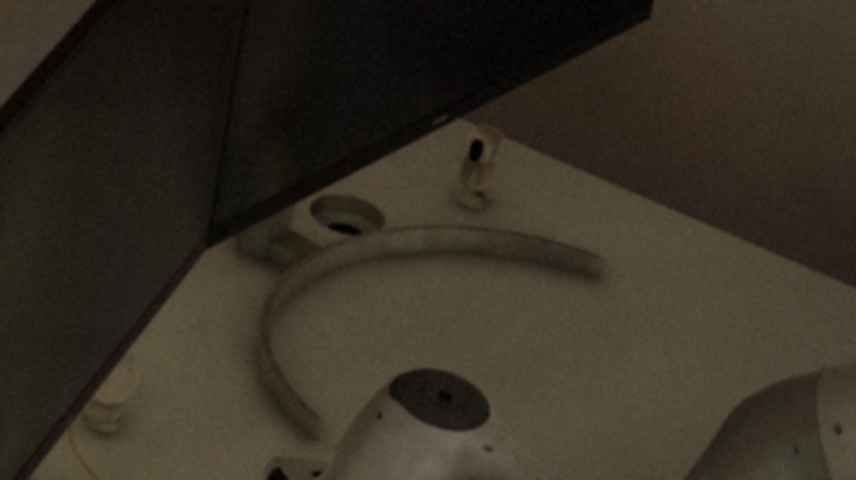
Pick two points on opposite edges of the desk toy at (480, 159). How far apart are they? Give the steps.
True size ≈ 7.2 cm
Edge pixels: (470, 206), (488, 125)
Size in pixels = √((488 − 470)² + (206 − 125)²) = 83 px
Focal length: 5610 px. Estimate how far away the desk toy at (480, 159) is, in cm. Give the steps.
Depth = focal length × true size ÷ size in pixels = 5610 × 7.2 ÷ 83 = 486.7 cm
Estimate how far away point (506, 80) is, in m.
4.57
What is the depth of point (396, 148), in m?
4.47
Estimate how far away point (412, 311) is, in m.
4.65
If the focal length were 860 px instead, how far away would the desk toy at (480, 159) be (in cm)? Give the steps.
Depth = focal length × true size ÷ size in pixels = 860 × 7.2 ÷ 83 = 74.6 cm
